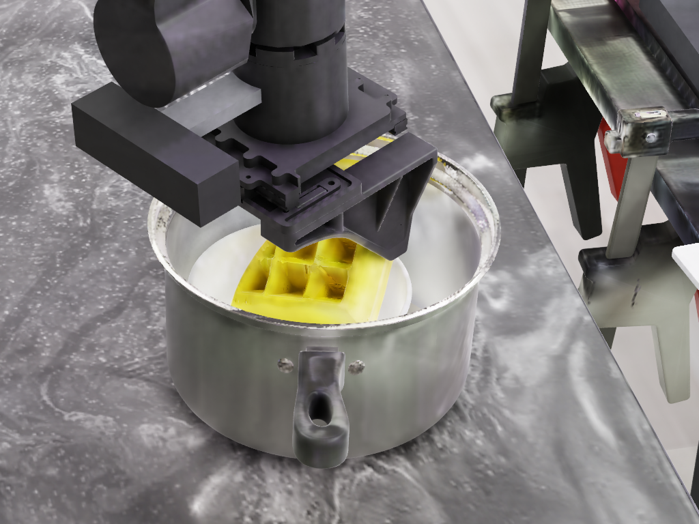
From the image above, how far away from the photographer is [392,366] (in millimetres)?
1295

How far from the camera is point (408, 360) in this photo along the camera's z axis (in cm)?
129.9

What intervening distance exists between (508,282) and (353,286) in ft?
0.498

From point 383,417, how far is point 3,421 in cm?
19.7

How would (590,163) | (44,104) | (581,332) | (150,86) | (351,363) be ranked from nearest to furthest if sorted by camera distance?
1. (150,86)
2. (351,363)
3. (581,332)
4. (44,104)
5. (590,163)

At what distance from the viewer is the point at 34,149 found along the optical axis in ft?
5.103

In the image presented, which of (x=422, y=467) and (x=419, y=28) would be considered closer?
(x=422, y=467)

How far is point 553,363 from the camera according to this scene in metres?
1.409

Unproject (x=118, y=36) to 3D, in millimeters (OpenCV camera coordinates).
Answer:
(-104, -102, 1196)

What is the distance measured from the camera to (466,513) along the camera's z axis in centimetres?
130.7

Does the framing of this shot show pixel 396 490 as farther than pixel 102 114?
Yes

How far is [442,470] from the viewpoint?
133.3 cm

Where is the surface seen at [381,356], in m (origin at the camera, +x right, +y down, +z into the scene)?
(0.016, 0.046, 1.288)

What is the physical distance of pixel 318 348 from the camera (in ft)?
4.143

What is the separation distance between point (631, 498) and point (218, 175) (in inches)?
11.05

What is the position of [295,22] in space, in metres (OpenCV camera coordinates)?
(-0.025, -0.111, 1.226)

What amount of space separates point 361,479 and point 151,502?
0.347ft

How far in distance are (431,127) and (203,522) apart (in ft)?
1.263

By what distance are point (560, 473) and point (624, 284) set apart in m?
0.253

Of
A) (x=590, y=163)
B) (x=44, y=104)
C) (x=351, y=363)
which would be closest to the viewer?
(x=351, y=363)

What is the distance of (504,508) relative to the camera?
1311 mm

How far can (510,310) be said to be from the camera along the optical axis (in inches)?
56.92

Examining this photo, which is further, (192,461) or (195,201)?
(192,461)
